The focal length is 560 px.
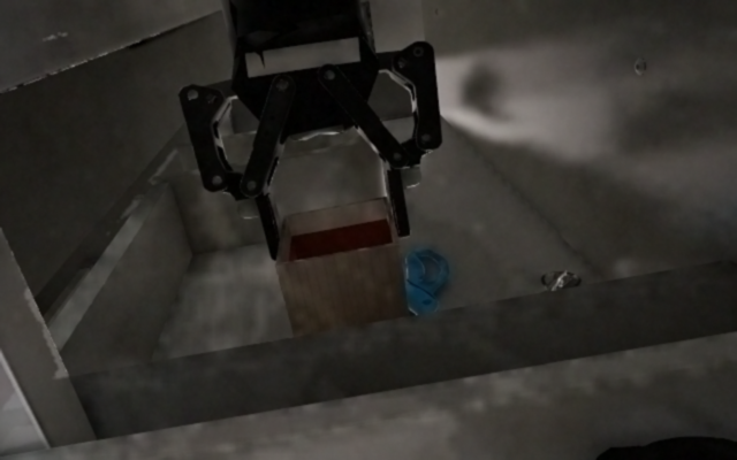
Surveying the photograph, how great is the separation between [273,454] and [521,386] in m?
0.092

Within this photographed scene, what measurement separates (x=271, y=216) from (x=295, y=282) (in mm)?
46

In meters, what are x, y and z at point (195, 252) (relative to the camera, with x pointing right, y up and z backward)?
(-0.163, -0.021, -0.532)

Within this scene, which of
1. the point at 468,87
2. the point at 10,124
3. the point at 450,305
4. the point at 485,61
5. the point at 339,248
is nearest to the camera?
the point at 10,124

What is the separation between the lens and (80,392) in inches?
9.46

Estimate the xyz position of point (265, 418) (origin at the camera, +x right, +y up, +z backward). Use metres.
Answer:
(-0.038, -0.069, -0.207)

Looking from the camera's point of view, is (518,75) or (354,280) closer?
(354,280)

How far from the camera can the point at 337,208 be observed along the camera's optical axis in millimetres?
344

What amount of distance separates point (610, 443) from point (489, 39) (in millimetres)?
448

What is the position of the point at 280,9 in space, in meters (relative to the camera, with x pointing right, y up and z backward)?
(-0.044, 0.110, -0.281)

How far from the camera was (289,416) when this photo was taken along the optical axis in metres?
0.206

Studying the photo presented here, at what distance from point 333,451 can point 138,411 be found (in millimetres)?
98

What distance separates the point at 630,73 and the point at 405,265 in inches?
8.53

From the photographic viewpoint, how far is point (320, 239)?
0.352 meters

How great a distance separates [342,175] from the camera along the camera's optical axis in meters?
0.520

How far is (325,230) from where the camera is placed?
350mm

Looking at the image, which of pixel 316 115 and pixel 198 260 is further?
pixel 198 260

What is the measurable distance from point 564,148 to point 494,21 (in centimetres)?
18.1

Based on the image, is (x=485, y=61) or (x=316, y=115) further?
(x=485, y=61)

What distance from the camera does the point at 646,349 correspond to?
21.6cm

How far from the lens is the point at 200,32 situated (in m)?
0.637

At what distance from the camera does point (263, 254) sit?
1.683 ft

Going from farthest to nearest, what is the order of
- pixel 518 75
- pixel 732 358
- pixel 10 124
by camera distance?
1. pixel 518 75
2. pixel 10 124
3. pixel 732 358
